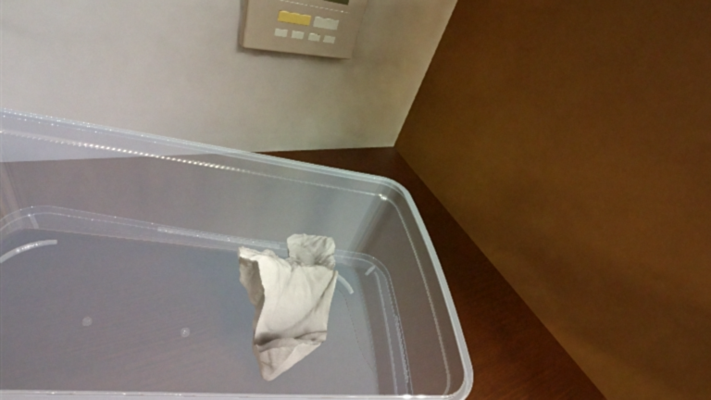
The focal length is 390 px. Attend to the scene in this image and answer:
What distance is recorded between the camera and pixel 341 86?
18.96 inches

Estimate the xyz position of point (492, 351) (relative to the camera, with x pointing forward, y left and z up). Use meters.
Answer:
(0.361, -0.127, -0.140)

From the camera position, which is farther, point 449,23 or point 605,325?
point 449,23

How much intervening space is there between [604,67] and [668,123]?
73 millimetres

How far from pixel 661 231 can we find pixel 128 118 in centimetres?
48.6

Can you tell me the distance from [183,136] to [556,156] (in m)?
0.388

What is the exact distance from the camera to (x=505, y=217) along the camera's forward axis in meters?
0.440

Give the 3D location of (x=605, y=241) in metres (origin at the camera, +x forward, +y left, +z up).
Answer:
(0.350, -0.225, -0.037)

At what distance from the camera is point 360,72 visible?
48.2cm

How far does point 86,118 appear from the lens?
36.5cm

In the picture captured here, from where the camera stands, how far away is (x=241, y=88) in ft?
1.376

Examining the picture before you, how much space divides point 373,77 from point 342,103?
0.169 ft

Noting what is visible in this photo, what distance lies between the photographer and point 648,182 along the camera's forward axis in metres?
0.319

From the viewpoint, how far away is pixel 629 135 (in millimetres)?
328

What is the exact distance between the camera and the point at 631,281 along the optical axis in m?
0.334

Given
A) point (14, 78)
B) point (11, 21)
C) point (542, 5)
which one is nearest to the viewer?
point (11, 21)

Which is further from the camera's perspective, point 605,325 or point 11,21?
point 605,325
